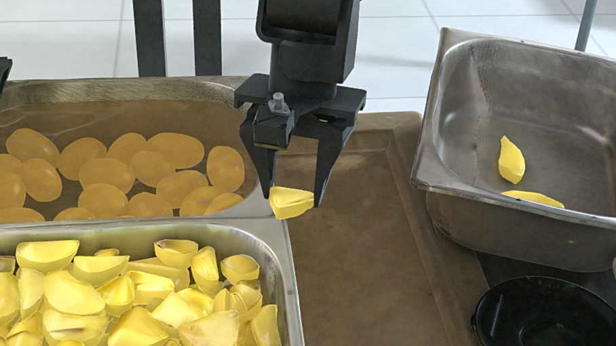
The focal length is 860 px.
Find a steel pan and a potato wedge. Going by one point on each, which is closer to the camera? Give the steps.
Steel pan: pixel (575, 127), depth: about 110.0 cm
Potato wedge: pixel (290, 206), depth: about 74.5 cm
Comparison: 74.5 < 110.0
Closer to the camera: potato wedge
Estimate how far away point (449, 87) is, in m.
1.071
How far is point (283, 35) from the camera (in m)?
0.695
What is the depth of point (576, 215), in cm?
81.5
